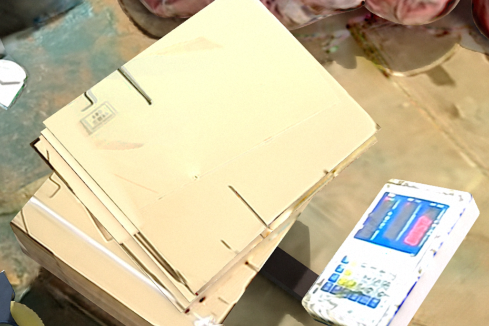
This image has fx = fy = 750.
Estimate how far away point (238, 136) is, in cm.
112.2
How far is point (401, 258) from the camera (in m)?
0.970
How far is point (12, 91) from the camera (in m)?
1.368
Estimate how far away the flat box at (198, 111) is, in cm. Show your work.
True span ≈ 32.6 cm
Opposite edges: (144, 50), (286, 210)
Span in pixels = √((286 − 144)² + (210 − 50)²) = 214 px
Depth = focal length × true span ÷ span in pixels = 750 × 32.6 ÷ 214 = 114.3 cm
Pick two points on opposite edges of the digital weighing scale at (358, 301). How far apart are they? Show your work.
True span ≈ 24.0 cm
Opposite edges: (318, 321), (409, 181)
Span in pixels = √((409 − 318)² + (321 − 181)²) = 167 px
